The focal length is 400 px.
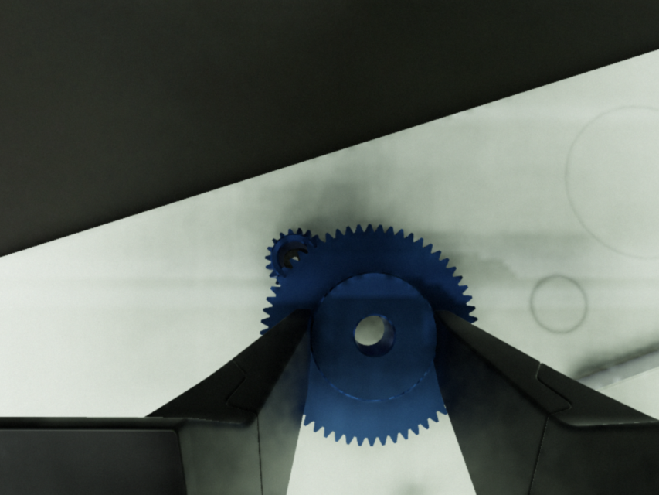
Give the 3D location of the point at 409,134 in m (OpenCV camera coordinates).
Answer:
(0.032, -0.045, 0.158)

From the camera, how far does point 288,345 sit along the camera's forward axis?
0.08m

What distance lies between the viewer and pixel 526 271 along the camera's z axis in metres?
0.15

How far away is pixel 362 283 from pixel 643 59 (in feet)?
0.52

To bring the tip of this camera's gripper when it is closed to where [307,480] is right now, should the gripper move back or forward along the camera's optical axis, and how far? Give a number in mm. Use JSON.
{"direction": "forward", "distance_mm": 33}

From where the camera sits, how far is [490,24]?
0.17m

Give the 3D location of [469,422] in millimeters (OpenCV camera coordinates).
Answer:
(30, 37, 83)

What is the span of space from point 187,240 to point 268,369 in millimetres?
96

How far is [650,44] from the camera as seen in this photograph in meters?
0.17

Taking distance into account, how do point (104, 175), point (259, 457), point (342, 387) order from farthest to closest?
point (104, 175) → point (342, 387) → point (259, 457)

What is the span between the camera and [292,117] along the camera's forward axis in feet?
0.54

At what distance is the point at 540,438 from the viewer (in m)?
0.06

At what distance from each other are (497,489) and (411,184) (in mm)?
108

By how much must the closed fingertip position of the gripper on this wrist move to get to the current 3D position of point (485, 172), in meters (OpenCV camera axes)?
(0.052, -0.052, 0.045)

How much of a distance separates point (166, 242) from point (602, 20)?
0.20 m

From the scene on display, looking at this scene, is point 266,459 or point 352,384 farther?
point 352,384

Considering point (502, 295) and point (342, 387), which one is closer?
point (342, 387)

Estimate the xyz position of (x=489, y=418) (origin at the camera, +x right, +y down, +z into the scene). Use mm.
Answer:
(30, 32, 75)

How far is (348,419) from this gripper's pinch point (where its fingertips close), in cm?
2.6

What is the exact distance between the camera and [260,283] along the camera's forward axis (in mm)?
152

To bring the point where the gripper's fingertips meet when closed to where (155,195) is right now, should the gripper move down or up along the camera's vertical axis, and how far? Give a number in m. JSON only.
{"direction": "up", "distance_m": 0.043}

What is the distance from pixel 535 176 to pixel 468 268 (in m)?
0.05

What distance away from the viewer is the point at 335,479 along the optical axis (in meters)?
0.14

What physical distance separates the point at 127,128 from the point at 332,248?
108mm

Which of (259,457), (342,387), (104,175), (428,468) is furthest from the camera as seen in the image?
(104,175)

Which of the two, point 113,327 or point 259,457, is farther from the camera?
point 113,327

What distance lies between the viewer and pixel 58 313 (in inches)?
5.97
